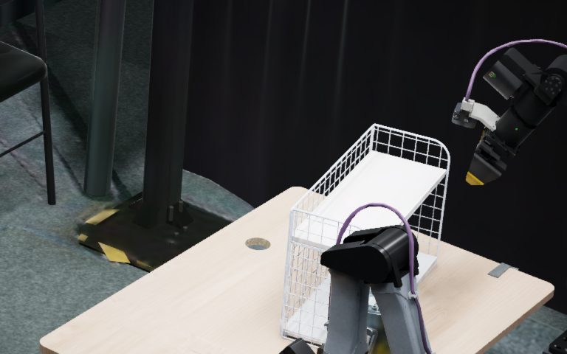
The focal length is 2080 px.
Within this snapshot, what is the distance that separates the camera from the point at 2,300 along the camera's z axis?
4964mm

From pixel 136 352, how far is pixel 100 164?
6.216 ft

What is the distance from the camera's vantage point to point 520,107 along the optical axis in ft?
11.770

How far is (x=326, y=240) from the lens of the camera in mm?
3559

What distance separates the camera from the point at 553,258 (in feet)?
15.804

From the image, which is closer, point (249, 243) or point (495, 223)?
point (249, 243)

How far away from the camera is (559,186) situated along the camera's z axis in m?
4.737

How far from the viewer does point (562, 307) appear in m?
4.846

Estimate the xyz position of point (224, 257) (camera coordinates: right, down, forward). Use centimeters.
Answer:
(-11.0, 15.1, 389.3)

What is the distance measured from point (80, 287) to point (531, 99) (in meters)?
1.782

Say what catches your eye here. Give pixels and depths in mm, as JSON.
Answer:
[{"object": "wire rack", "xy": [289, 239], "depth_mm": 3564}]

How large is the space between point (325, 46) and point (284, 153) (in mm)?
350

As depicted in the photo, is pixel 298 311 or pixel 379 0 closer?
pixel 298 311

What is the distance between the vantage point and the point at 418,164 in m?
3.849

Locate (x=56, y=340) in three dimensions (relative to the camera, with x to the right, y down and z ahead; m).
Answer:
(-0.392, 0.282, 3.589)

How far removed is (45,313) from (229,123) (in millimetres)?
825

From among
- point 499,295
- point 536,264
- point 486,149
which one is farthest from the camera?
point 536,264

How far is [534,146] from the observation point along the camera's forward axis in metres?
4.739
